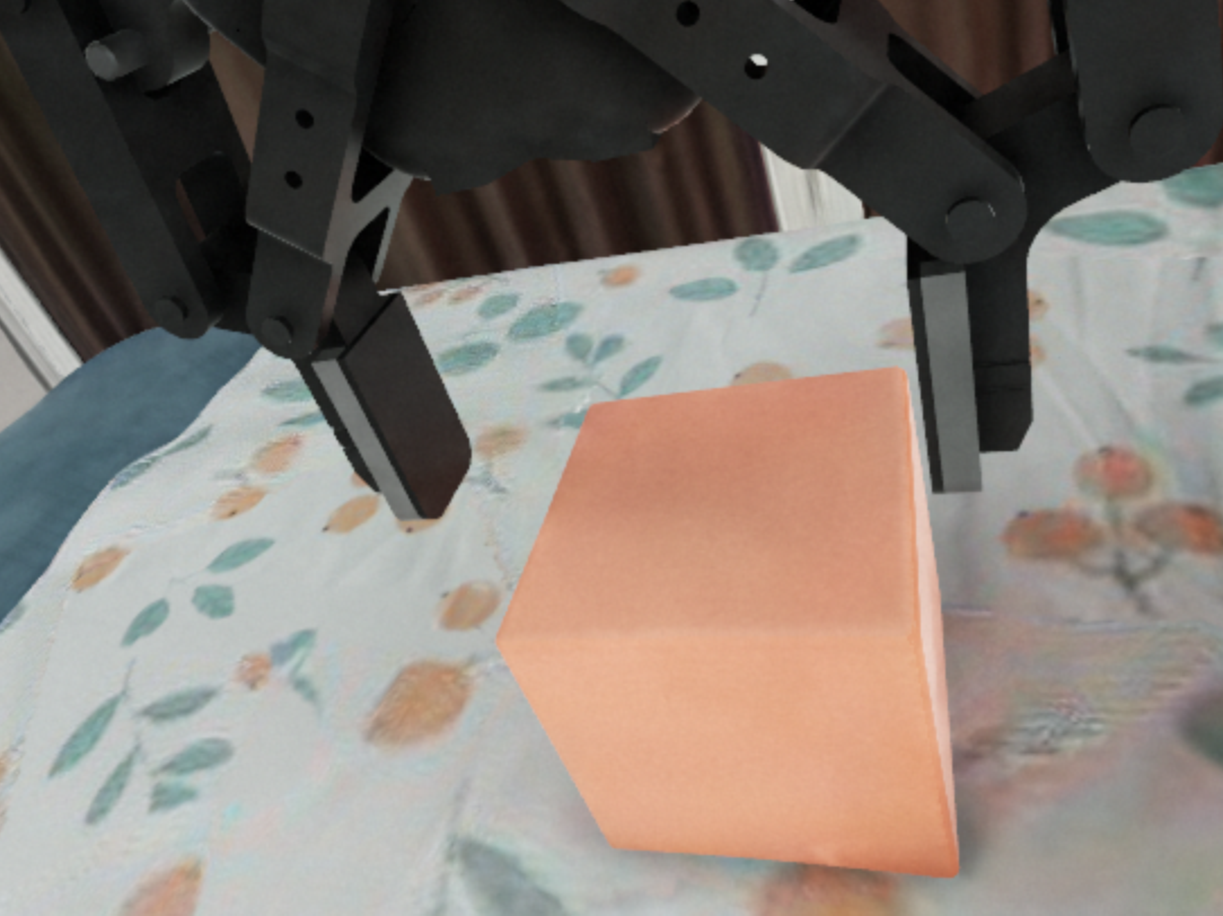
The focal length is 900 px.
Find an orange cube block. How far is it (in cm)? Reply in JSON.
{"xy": [781, 700], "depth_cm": 14.8}
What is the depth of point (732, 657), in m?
0.144
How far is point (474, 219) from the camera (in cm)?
51.8
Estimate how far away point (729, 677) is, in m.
0.148
